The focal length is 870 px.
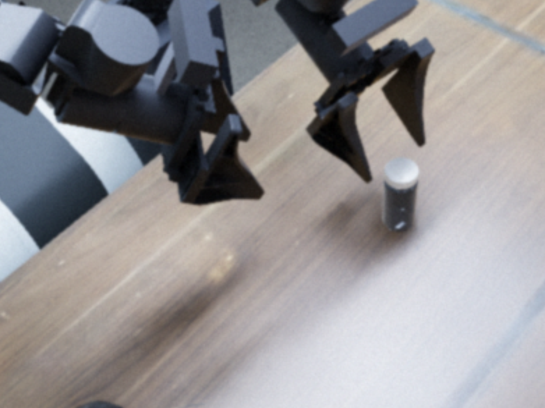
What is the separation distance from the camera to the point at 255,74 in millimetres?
2435

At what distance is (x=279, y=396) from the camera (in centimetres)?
87.7

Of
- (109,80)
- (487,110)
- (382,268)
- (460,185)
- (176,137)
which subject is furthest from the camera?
(487,110)

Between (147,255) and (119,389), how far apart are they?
166 millimetres

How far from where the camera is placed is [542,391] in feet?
2.83

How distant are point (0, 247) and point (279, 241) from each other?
0.50 m

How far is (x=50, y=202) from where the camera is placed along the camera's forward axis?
4.319 ft

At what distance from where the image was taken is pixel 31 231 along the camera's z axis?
1300 mm

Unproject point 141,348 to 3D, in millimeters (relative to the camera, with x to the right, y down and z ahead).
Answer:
(-138, 153, 921)

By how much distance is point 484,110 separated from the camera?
3.598 feet

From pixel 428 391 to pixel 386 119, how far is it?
14.63 inches

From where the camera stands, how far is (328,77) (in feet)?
2.94

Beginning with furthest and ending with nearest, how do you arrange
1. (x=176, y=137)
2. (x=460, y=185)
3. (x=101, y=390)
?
(x=460, y=185) > (x=101, y=390) > (x=176, y=137)

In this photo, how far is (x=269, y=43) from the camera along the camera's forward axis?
251.0 centimetres

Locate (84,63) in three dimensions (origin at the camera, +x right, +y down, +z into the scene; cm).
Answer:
(-14.9, -11.1, 68.3)

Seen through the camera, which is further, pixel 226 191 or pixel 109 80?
pixel 226 191

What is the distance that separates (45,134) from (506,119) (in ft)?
2.26

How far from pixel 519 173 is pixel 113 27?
0.55 metres

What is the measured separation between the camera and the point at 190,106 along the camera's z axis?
0.75m

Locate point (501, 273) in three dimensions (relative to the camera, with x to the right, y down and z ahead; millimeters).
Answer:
(244, 74, 948)

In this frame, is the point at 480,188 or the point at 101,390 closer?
the point at 101,390

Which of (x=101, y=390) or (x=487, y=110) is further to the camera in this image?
(x=487, y=110)

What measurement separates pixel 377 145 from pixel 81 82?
0.47 m
